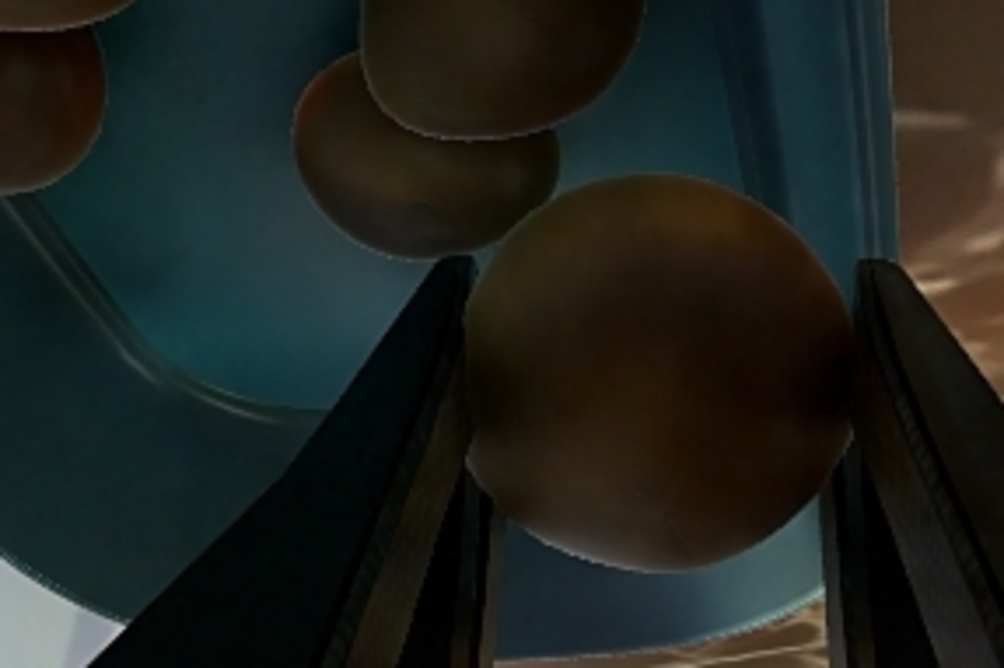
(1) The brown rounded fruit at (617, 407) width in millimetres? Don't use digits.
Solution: Thirty-one millimetres.
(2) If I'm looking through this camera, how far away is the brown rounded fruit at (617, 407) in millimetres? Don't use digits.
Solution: Eighty-four millimetres.
